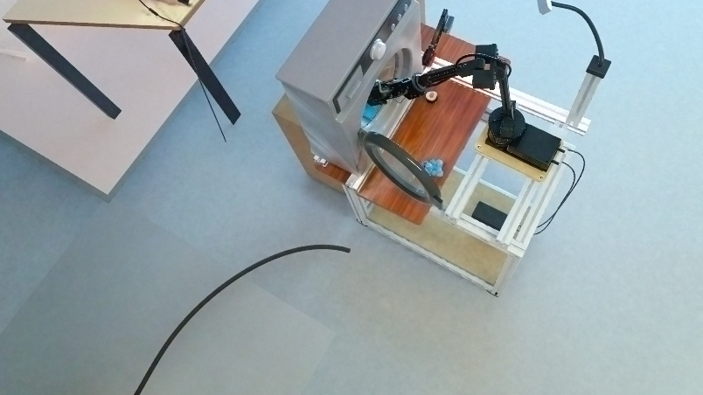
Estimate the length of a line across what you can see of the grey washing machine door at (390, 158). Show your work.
Real size ~ 28.2 cm
Edge pixels: (362, 130), (442, 209)
Apparent size = sqrt((442 - 362)**2 + (209 - 130)**2) = 112 px
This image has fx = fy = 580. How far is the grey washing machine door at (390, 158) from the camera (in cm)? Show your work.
Distance = focal length * real size / apparent size = 580 * 28.2 / 112 = 146.0 cm
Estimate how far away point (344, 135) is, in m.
1.394
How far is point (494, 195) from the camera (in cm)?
226.6
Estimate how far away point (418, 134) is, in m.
1.731
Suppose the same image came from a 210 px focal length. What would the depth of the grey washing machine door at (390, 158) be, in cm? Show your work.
Distance = focal length * real size / apparent size = 210 * 28.2 / 112 = 52.9 cm
